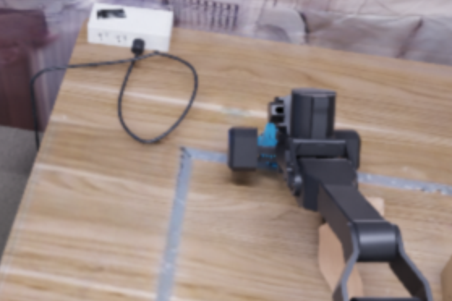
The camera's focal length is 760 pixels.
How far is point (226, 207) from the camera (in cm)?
111.1
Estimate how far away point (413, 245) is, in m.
1.082
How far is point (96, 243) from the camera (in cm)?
106.2
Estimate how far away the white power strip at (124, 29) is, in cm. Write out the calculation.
Real size ≈ 14.3 cm
Endpoints: (87, 25), (171, 34)
Size in the image = √((171 − 87)² + (34 − 25)²) = 84 px
Depth = focal length × real size / size in the image = 760 × 14.3 / 84 = 129.4 cm
